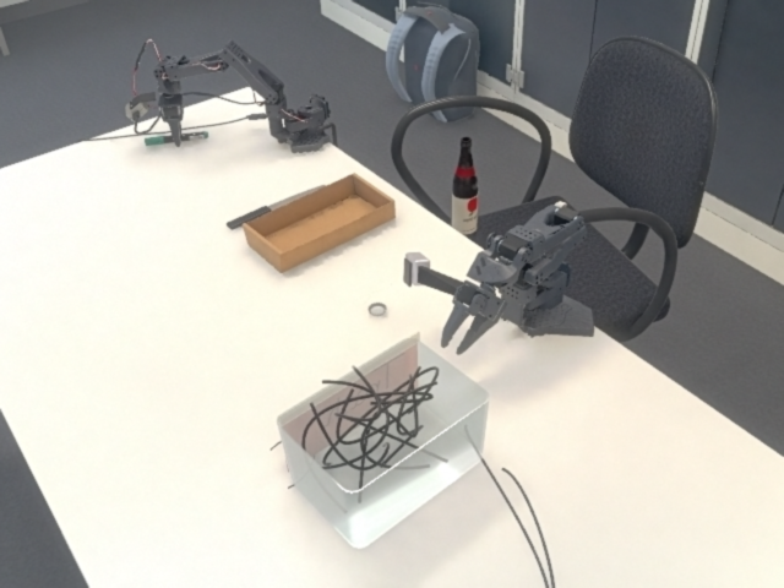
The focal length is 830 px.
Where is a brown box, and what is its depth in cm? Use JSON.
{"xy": [359, 207], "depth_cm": 158.0}
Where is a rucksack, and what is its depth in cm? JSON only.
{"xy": [433, 33], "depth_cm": 319.9}
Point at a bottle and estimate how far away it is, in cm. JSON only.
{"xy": [466, 169], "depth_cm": 179.9}
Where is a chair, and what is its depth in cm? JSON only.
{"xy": [659, 164], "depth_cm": 172.0}
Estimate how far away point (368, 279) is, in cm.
141.4
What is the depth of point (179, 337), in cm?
132.0
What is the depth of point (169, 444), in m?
1.15
